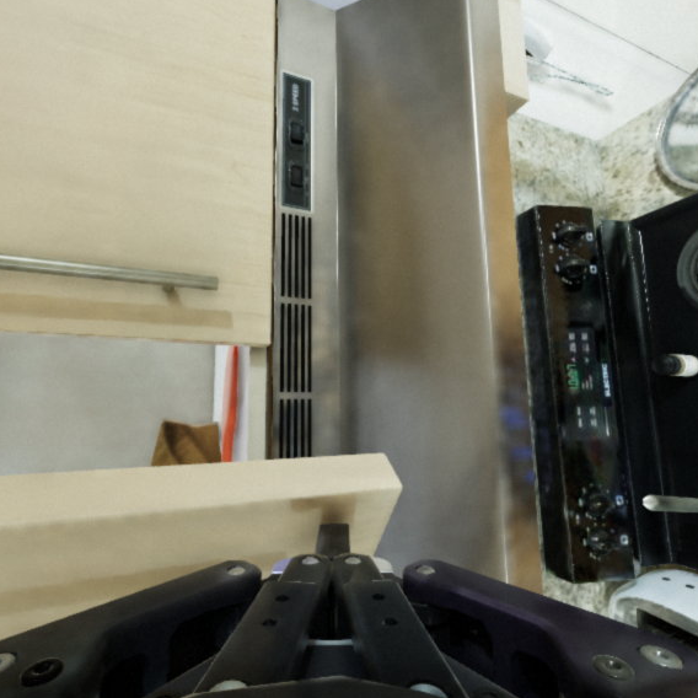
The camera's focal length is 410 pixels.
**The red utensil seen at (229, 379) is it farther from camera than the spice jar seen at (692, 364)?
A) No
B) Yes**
A

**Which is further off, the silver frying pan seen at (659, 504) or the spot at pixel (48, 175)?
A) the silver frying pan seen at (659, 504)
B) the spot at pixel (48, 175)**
A

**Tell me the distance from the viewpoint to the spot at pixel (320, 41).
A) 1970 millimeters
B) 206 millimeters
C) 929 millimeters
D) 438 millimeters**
D

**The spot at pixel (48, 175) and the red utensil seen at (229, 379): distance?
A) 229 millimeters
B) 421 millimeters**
A

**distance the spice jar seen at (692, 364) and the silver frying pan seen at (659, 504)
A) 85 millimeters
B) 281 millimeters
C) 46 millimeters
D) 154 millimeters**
B

